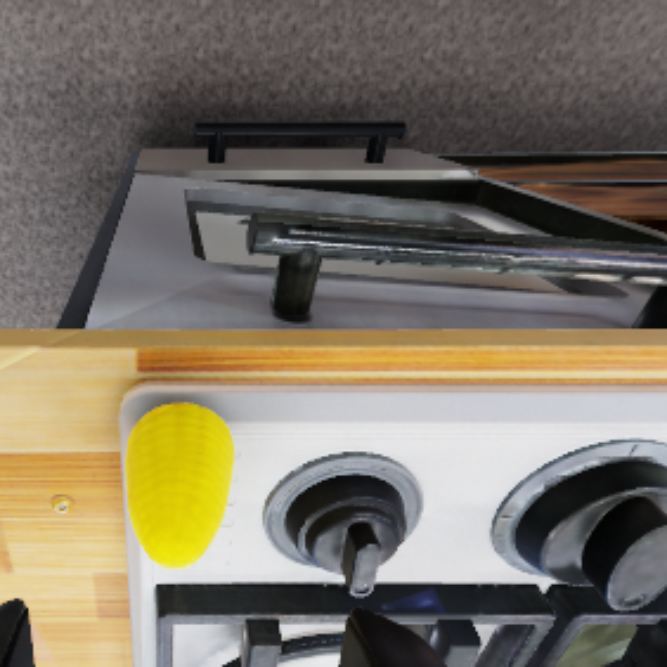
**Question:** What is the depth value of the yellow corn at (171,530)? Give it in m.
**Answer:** The camera is 0.100 metres from the yellow corn at (171,530).

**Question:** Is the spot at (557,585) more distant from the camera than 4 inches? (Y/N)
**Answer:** Y.

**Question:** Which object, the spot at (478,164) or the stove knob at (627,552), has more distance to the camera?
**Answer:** The spot at (478,164) is further.

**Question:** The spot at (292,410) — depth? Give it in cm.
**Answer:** Looks like 14.3 centimetres.

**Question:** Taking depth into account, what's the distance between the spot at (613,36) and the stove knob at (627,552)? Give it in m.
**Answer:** Best guess: 0.691 metres.

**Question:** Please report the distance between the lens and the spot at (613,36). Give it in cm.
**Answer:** It's 70.6 centimetres away.

